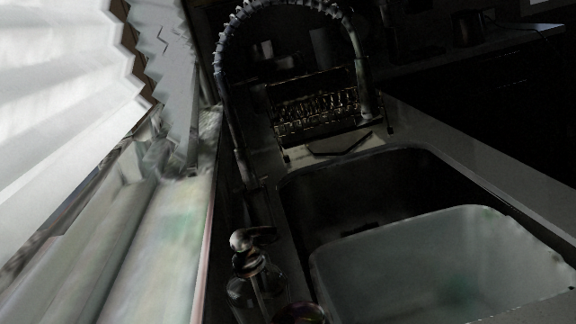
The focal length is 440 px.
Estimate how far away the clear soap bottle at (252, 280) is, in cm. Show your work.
Actual size ~ 7.3 cm
Endpoints: (228, 280), (288, 280)
Size in the image = 288 - 228 = 60 px
Depth = focal length * actual size / size in the image = 440 * 7.3 / 60 = 53.5 cm
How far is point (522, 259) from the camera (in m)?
0.753
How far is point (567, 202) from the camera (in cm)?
74.6
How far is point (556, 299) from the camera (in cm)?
55.3
